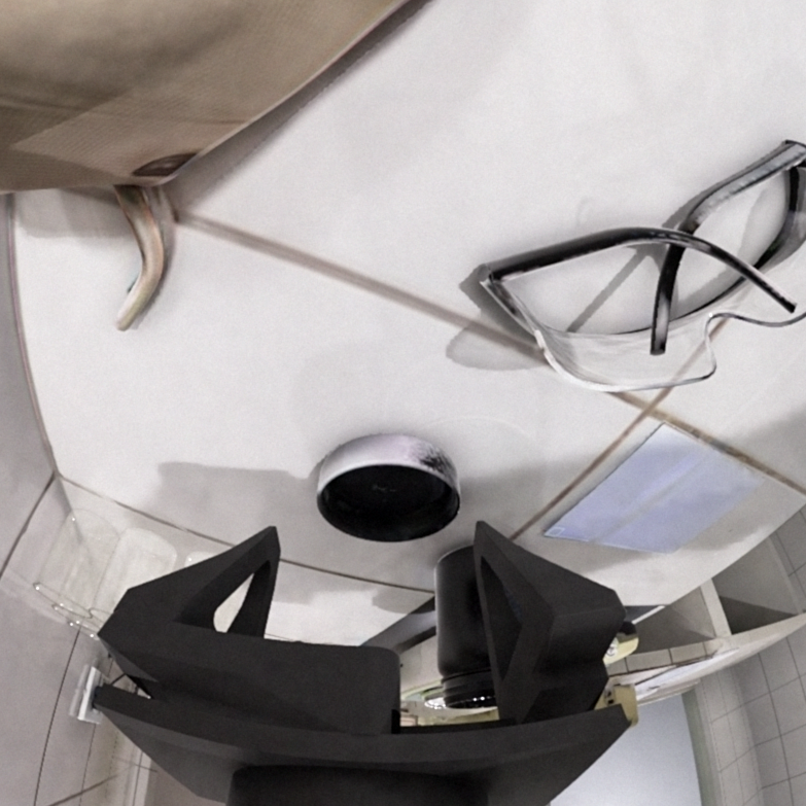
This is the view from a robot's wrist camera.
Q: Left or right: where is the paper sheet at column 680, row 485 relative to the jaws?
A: right
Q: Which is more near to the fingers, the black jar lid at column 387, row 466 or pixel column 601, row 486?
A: the black jar lid at column 387, row 466
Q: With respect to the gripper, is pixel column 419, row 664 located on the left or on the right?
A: right
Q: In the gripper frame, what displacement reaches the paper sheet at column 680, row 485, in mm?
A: right 177 mm, then down 15 mm, then forward 44 mm
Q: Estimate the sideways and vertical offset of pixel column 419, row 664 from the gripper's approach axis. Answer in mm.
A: right 29 mm, then down 247 mm
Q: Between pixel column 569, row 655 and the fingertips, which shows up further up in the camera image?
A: the fingertips
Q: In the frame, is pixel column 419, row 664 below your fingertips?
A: yes
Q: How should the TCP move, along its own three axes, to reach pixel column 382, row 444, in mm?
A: right 3 mm, then up 30 mm, then forward 23 mm
